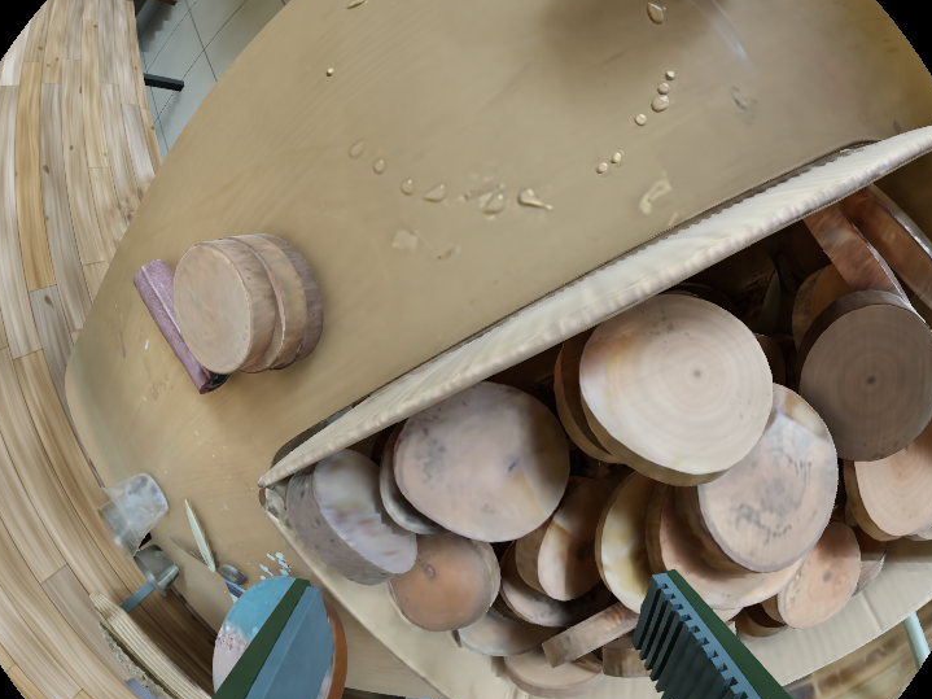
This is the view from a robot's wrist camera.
From the end effector fingertips to the wooden disc at [468, 473] it is 7.3 centimeters.
The approach depth from the fingertips to pixel [520, 566] is about 7.9 centimeters.
Distance from the claw tips to pixel [384, 261] is estimated at 16.4 centimeters.
